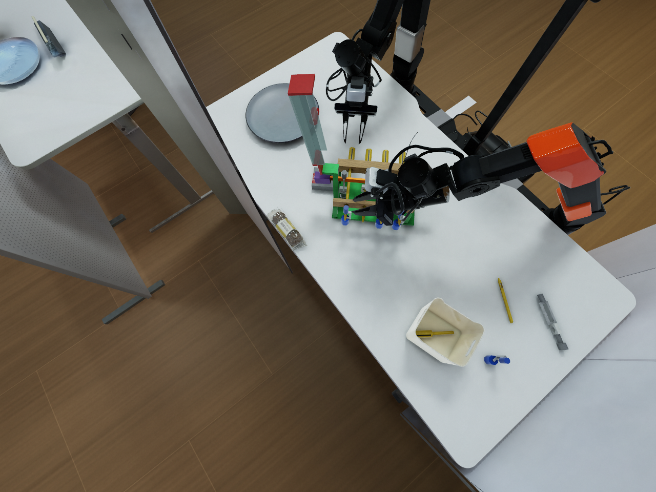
Question: Could you tell me how far apart the surface at (378, 104) and the wrapped snack packet located at (293, 234) really are? Use m. Leave out the unit.
Answer: 0.512

Question: The wrapped snack packet located at (293, 234) and the dark wedge located at (59, 50): which one is nearer to the camera?
Answer: wrapped snack packet

Question: In this picture, how far from the camera is the grey slotted bar located at (553, 324)? Use m. Leave out the unit.
Answer: 0.736

Question: Can you tell how far the cream box located at (438, 313) is from the camera? Use m. Leave out the unit.
Answer: 0.754

Question: Is the surface at (329, 171) less than 2 metres from the camera? Reply YES or NO.
Answer: YES

